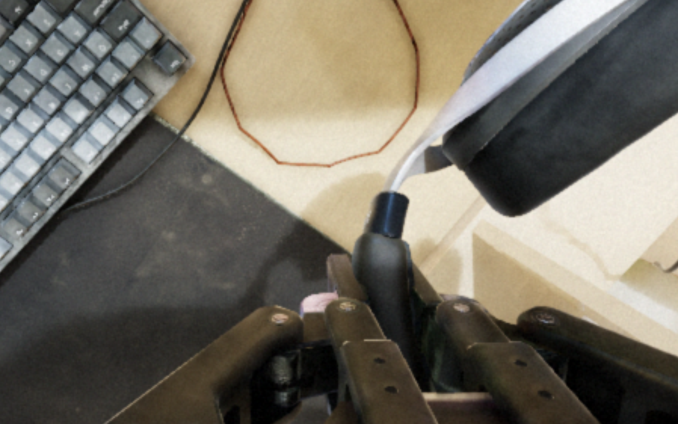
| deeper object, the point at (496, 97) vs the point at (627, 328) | point at (627, 328) |
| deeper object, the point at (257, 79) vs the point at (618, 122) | point at (257, 79) |
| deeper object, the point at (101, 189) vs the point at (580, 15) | point at (101, 189) |
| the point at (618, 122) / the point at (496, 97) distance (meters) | 0.03 |
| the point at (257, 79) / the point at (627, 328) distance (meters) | 0.34 |
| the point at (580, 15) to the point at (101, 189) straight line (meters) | 0.36 |
